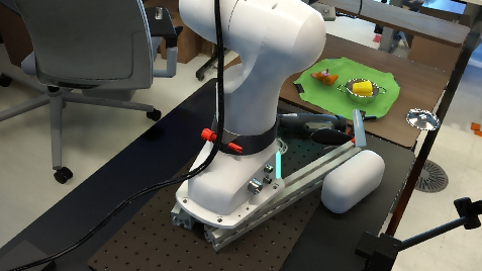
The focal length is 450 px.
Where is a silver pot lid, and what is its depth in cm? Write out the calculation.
Location: (419, 122)
Opposite edges: (406, 119), (439, 119)
Apparent size = 439 - 406 = 33 px
Actual size: about 9.8 cm
Depth = focal length * actual size / apparent size = 450 * 9.8 / 33 = 133.6 cm
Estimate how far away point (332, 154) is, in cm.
100.2
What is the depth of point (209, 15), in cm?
67.9
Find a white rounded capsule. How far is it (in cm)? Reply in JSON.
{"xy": [342, 185], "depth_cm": 88.2}
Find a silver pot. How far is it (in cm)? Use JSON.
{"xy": [349, 85], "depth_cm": 134.9}
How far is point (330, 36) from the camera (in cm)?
162.2
